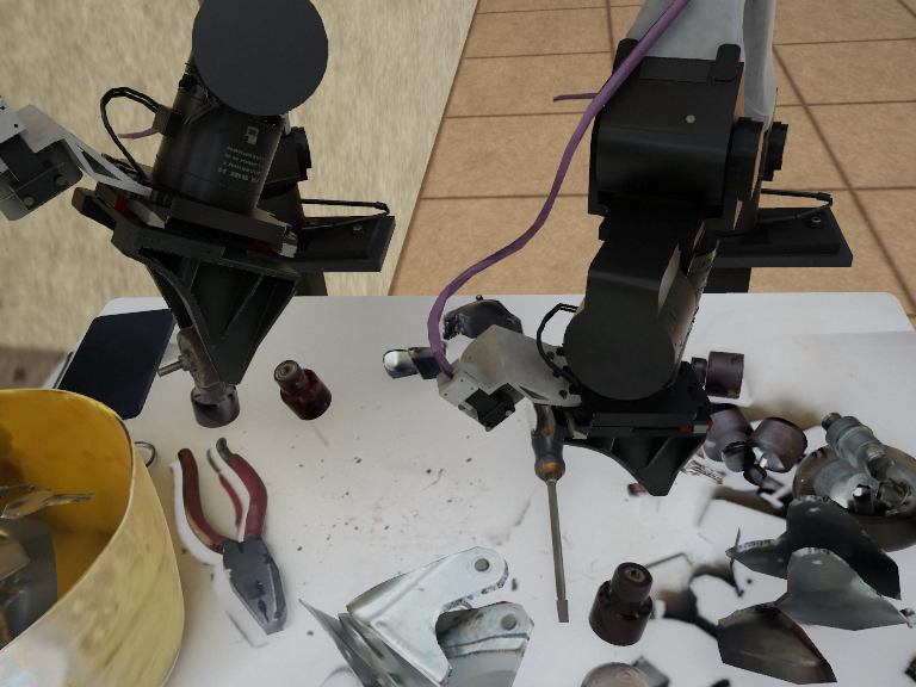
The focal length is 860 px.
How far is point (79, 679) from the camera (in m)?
0.437
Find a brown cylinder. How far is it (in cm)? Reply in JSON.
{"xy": [203, 369], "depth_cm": 49.4}
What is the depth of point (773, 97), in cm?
73.0
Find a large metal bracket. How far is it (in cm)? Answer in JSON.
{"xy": [410, 645], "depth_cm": 43.7}
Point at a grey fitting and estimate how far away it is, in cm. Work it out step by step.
Location: (846, 437)
Edge pixels: (827, 415), (889, 476)
Size in the image = √((889 - 827)² + (476 - 415)²) = 87 px
True size ≈ 6.0 cm
Distance from the camera = focal length × true size / size in the image = 860 × 6.0 / 87 = 59.3 cm
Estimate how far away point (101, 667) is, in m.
0.449
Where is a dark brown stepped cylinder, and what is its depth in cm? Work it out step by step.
Location: (611, 619)
Edge pixels: (608, 642), (639, 564)
Size in the image = √((639 - 608)² + (642 - 564)²) = 84 px
True size ≈ 5.0 cm
Distance from the camera = focal length × true size / size in the image = 860 × 5.0 / 84 = 51.2 cm
